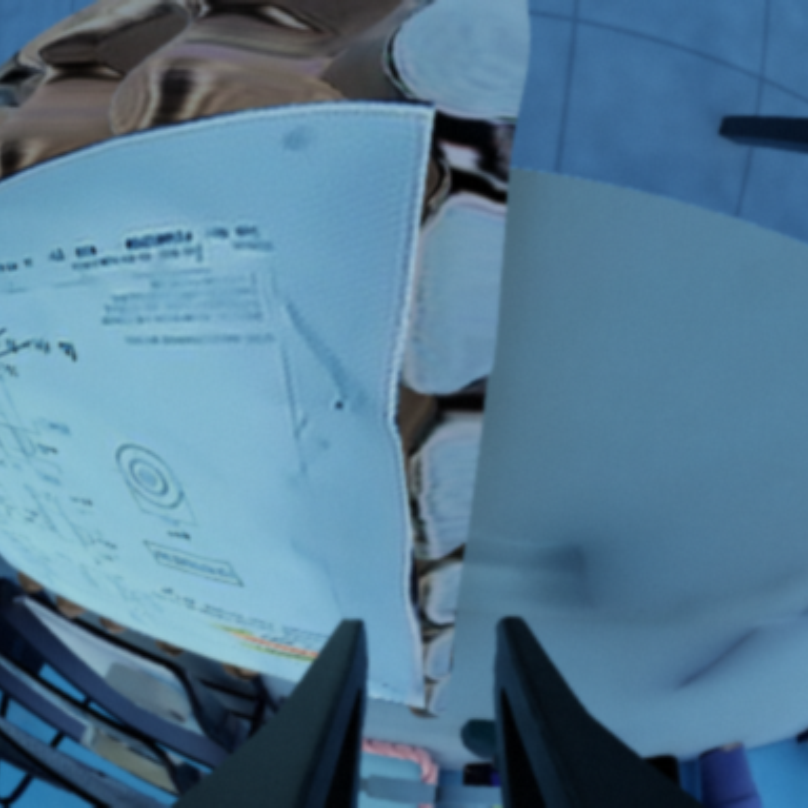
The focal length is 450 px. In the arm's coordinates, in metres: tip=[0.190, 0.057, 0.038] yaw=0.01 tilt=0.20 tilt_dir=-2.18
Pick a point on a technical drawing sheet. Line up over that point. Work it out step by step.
Technical drawing sheet: at (236, 472)
Spot straight below the gripper: (441, 555)
Error right in the image: about -0.047 m
Error up in the image: about 0.026 m
Image right, in the arm's axes = (cos(yaw), sin(yaw)) = (cos(0.01), sin(0.01)) = (1.000, 0.010)
Image up, in the arm's axes = (-sin(yaw), cos(yaw)) = (-0.010, 1.000)
Move = error right * image right + error up * image up = -0.047 * (1.000, 0.010) + 0.026 * (-0.010, 1.000) = (-0.047, 0.026) m
Target = tip + move = (0.190, 0.057) + (-0.047, 0.026) = (0.143, 0.083) m
Distance to move = sqrt((-0.047)^2 + 0.026^2) = 0.054 m
Already lined up (within 0.02 m)? 0.054 >= 0.02, so no
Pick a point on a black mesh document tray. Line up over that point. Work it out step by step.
Black mesh document tray: at (207, 708)
Spot straight below the gripper: (441, 555)
Error right in the image: about -0.177 m
Error up in the image: about -0.263 m
Image right, in the arm's axes = (cos(yaw), sin(yaw)) = (cos(0.01), sin(0.01)) = (1.000, 0.010)
Image up, in the arm's axes = (-sin(yaw), cos(yaw)) = (-0.010, 1.000)
Move = error right * image right + error up * image up = -0.177 * (1.000, 0.010) + (-0.263) * (-0.010, 1.000) = (-0.174, -0.265) m
Target = tip + move = (0.190, 0.057) + (-0.174, -0.265) = (0.016, -0.208) m
Distance to move = sqrt((-0.174)^2 + (-0.265)^2) = 0.317 m
Already lined up (within 0.02 m)? 0.317 >= 0.02, so no
